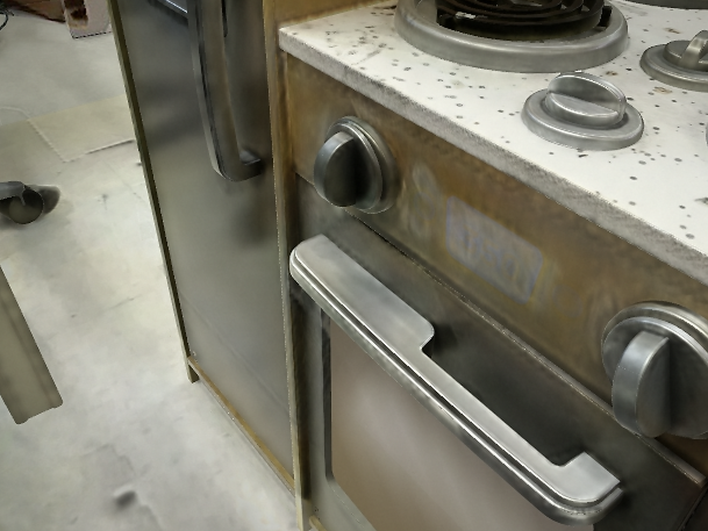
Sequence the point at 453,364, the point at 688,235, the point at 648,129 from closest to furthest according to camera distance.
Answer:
the point at 688,235 → the point at 648,129 → the point at 453,364

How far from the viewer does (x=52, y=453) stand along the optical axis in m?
0.823

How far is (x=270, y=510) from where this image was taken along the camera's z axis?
0.768 m

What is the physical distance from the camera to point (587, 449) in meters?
0.319

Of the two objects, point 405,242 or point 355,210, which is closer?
point 405,242

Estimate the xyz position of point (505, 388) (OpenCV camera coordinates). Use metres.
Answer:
(0.080, 0.066, 0.354)

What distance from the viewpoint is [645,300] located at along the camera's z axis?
0.262m

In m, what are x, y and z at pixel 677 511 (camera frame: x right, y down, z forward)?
(0.139, 0.106, 0.287)

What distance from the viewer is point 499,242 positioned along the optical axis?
1.036 feet

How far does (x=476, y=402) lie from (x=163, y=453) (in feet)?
1.938

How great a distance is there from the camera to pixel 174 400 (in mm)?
889

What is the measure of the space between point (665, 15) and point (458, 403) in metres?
0.278

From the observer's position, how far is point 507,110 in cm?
31.1

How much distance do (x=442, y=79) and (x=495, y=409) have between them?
0.591 feet

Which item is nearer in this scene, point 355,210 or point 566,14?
point 566,14

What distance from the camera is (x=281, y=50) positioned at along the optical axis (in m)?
0.397

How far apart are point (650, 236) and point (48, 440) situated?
31.64 inches
